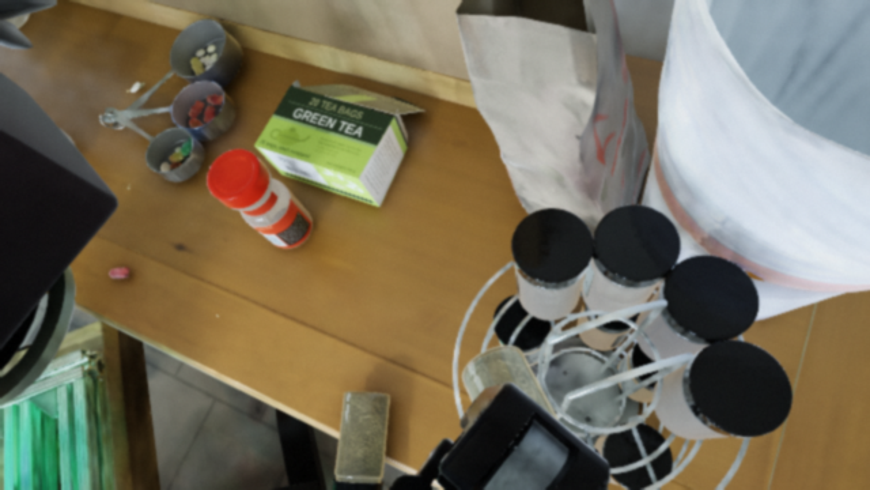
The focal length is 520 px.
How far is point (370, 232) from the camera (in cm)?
57.6
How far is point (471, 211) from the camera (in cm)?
56.4
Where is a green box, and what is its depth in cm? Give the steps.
Position in the image: (305, 124)
Edge pixels: (273, 113), (403, 157)
Size in pixels = sqrt((403 - 273)^2 + (157 - 113)^2) = 137 px
Physical size: about 15.0 cm
Distance from the camera = focal length * physical size / size in pixels = 520 * 15.0 / 137 = 56.9 cm
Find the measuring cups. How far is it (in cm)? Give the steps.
Position in the image: (203, 86)
Edge pixels: (149, 142), (240, 49)
Size in pixels = sqrt((240 - 149)^2 + (142 - 49)^2) = 130 px
Physical size: about 16.5 cm
Distance from the camera = focal length * physical size / size in pixels = 520 * 16.5 / 130 = 66.0 cm
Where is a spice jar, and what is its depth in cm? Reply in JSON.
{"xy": [733, 407], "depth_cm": 24.6}
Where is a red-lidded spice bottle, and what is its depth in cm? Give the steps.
Position in the image: (272, 207)
Edge pixels: (261, 232), (296, 197)
Size in pixels = sqrt((296 - 261)^2 + (232 - 197)^2) = 49 px
Physical size: about 5.1 cm
Distance from the camera = focal length * physical size / size in pixels = 520 * 5.1 / 49 = 54.1 cm
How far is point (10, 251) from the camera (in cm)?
5.1
